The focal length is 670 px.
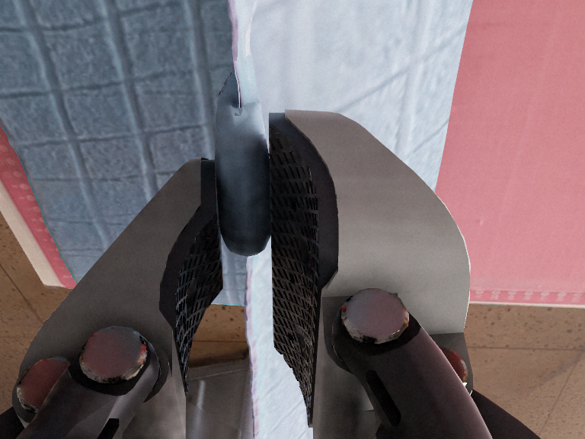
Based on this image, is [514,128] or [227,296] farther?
[227,296]

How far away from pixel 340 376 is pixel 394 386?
0.035ft

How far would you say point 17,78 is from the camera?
0.306 m

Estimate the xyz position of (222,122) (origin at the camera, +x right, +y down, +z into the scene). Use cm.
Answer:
(-1.2, -1.6, 11.4)

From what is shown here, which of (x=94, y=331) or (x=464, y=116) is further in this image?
(x=464, y=116)

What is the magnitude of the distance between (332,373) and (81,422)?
3.0cm

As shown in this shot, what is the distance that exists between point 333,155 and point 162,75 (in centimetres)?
22.5

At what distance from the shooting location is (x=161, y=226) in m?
0.106

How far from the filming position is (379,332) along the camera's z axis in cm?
7.7

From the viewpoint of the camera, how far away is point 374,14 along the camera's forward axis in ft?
0.442

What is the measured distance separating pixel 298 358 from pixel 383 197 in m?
0.051

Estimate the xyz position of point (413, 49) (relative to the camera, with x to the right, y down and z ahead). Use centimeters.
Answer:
(2.8, -3.9, 15.4)

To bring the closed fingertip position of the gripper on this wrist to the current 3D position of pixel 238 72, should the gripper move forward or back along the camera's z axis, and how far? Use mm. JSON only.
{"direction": "back", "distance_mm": 20}

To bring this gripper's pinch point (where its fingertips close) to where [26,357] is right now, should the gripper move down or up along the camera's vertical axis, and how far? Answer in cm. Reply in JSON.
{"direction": "down", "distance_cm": 2.9}

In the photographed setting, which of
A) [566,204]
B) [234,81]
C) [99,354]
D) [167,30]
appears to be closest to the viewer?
[99,354]

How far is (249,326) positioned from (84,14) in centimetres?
17.1

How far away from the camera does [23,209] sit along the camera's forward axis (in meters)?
0.392

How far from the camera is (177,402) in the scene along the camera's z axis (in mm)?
95

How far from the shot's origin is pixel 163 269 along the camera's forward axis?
0.328 feet

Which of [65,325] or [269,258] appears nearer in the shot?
[65,325]

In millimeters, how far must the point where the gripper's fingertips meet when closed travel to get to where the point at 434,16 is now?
60

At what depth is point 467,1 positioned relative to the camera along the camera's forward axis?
16.2 centimetres

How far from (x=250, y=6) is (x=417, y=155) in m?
0.095

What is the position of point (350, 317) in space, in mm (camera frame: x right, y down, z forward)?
(7, 11, 79)

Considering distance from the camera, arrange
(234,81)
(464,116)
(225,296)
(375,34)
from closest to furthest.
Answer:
(234,81) < (375,34) < (464,116) < (225,296)

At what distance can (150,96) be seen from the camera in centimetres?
30.9

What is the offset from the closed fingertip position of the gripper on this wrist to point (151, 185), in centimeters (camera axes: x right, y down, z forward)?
(-6.5, -0.8, 22.7)
